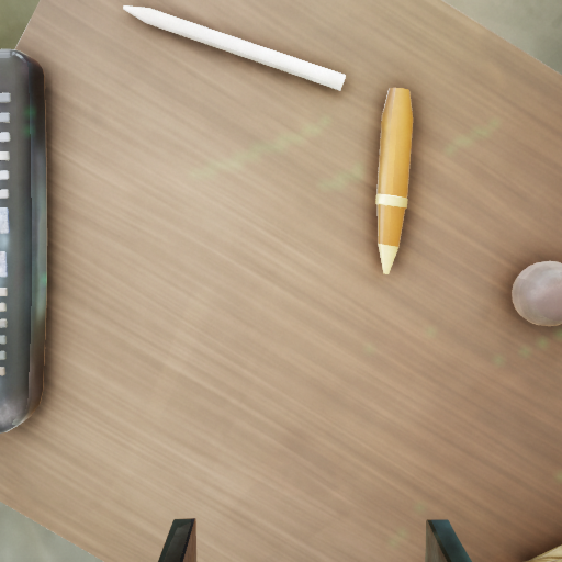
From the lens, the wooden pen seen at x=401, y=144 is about 28.4 centimetres away.
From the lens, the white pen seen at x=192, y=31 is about 28.5 centimetres away.
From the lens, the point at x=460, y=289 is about 30.4 centimetres away.
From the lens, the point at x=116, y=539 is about 33.0 centimetres away.
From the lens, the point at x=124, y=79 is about 29.7 centimetres away.
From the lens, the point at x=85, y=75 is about 29.8 centimetres away.
